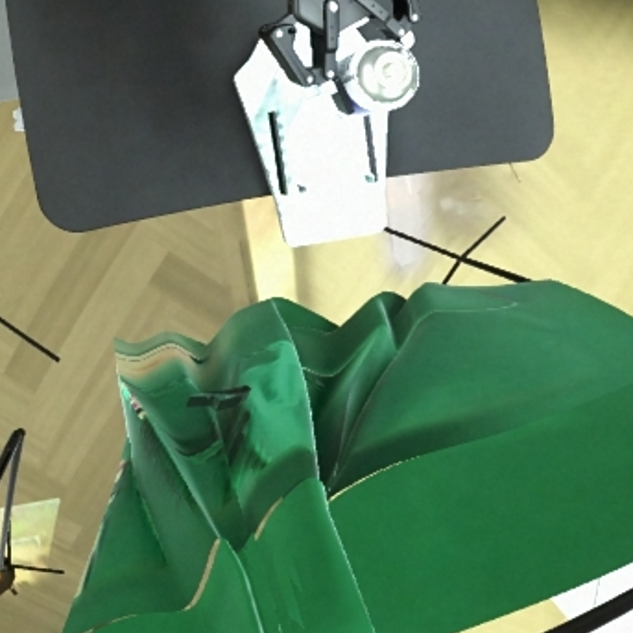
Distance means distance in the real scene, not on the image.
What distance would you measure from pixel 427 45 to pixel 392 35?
256mm

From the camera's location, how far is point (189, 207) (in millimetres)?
676

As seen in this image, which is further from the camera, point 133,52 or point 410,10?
point 133,52

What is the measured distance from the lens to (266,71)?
2.090 ft

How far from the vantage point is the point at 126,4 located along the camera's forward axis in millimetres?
598

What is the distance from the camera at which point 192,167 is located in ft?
2.183

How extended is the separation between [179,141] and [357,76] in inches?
10.89

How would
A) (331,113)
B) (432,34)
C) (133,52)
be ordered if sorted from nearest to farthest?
(331,113) < (133,52) < (432,34)

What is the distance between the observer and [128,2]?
59.8 centimetres

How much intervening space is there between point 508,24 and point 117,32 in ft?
1.657

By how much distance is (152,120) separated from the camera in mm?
641

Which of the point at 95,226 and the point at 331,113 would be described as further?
the point at 95,226

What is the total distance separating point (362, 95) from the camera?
0.460m

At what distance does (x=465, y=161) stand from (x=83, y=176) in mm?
478

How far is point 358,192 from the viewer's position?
0.698 m

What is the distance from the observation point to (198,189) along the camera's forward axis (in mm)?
673

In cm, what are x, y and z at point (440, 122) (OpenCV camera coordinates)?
(15.9, -24.9, 72.2)

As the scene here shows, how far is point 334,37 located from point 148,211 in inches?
12.83

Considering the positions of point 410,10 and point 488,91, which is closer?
point 410,10

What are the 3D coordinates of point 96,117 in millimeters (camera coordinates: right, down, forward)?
(-251, -232, 624)

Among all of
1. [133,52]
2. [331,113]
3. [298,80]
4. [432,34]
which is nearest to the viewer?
[298,80]

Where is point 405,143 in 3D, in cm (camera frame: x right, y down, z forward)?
(11.2, -21.8, 71.8)

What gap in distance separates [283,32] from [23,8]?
14.78 inches
